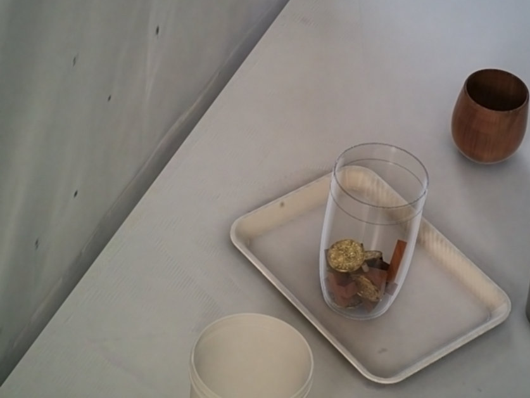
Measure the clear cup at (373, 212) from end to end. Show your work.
Physical size ≈ 16.6 cm
Edge pixels: (352, 318), (387, 144)
Size in pixels = sqrt((387 - 352)^2 + (318 - 144)^2) = 177 px
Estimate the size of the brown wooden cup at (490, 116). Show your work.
Physical size ≈ 9.6 cm
Edge pixels: (479, 162), (502, 70)
Size in pixels = sqrt((502 - 479)^2 + (162 - 70)^2) = 95 px
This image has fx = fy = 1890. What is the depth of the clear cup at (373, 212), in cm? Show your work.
Distance = focal length * physical size / size in pixels = 1890 * 16.6 / 177 = 177.3 cm
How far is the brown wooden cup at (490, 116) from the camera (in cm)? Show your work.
Distance = focal length * physical size / size in pixels = 1890 * 9.6 / 95 = 191.0 cm
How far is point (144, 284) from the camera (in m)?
1.750
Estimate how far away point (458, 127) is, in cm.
189.5
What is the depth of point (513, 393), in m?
1.707
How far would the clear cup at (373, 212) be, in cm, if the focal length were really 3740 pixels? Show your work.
Distance = focal length * physical size / size in pixels = 3740 * 16.6 / 177 = 350.8 cm
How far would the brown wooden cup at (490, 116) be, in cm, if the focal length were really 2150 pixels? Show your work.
Distance = focal length * physical size / size in pixels = 2150 * 9.6 / 95 = 217.3 cm
